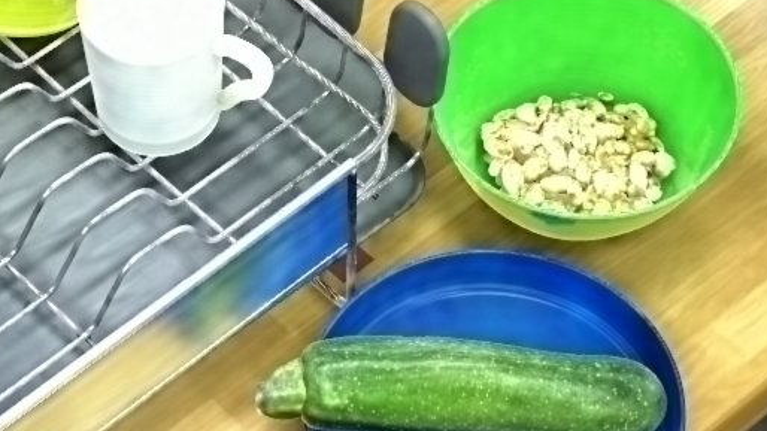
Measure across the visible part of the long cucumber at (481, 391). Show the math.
True size ≈ 19.2 cm
Opposite edges: (268, 377), (666, 404)
Size in pixels = √((666 - 268)² + (404 - 377)²) = 399 px
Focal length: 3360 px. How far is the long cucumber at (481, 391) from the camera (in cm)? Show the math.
Distance = focal length · true size / size in pixels = 3360 · 19.2 / 399 = 161.7 cm
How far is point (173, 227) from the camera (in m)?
1.694
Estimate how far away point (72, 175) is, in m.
1.651
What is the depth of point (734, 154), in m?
1.755
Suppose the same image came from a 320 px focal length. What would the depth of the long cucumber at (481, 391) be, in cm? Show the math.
Distance = focal length · true size / size in pixels = 320 · 19.2 / 399 = 15.4 cm
